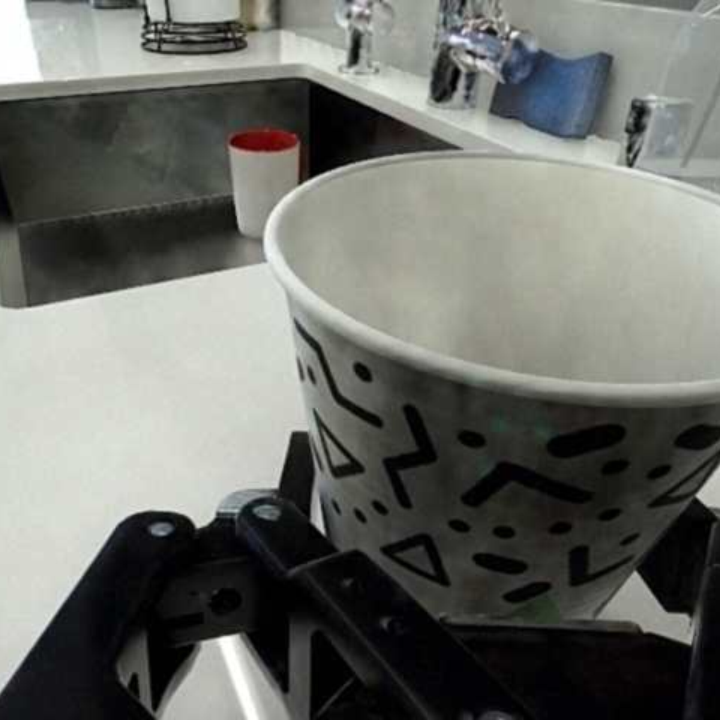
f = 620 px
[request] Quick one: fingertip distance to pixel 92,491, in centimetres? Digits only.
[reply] 11.9
